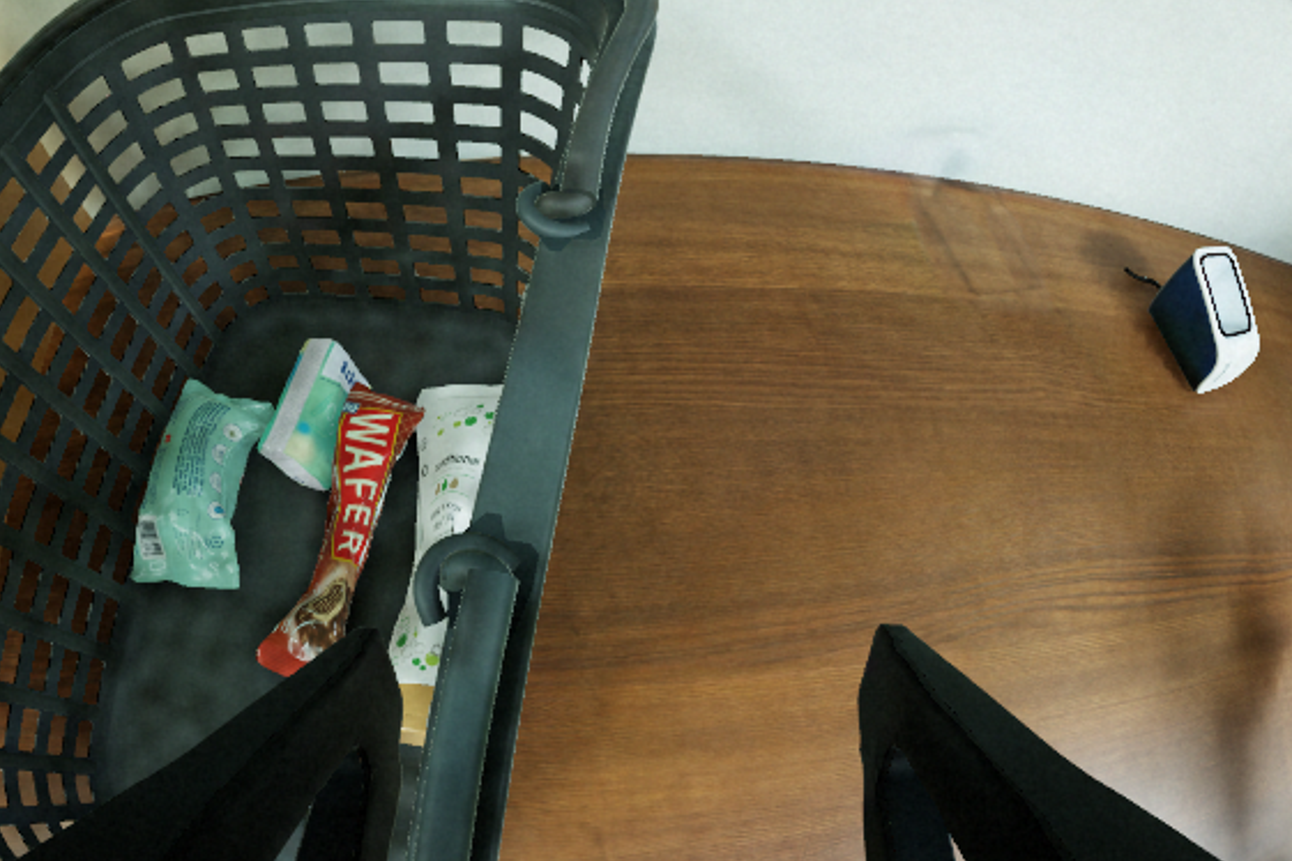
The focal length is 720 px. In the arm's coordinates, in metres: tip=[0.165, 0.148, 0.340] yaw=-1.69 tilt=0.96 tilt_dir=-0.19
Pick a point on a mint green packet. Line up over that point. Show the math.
Mint green packet: at (187, 500)
Going straight down, the gripper lands at: (588, 751)
Error right in the picture ≈ -0.225 m
Error up in the picture ≈ 0.113 m
Picture right, in the arm's axes = (cos(yaw), sin(yaw)) = (cos(-1.69), sin(-1.69)) = (-0.119, -0.993)
Picture up, in the arm's axes = (-sin(yaw), cos(yaw)) = (0.993, -0.119)
Move = error right × picture right + error up × picture up = -0.225 × (-0.119, -0.993) + 0.113 × (0.993, -0.119) = (0.139, 0.210) m
Target = tip + move = (0.165, 0.148) + (0.139, 0.210) = (0.304, 0.358) m
Length of the move = √(0.139² + 0.210²) = 0.252 m
Lined up to begin with (within 0.02 m)? 0.252 ≥ 0.02, so no
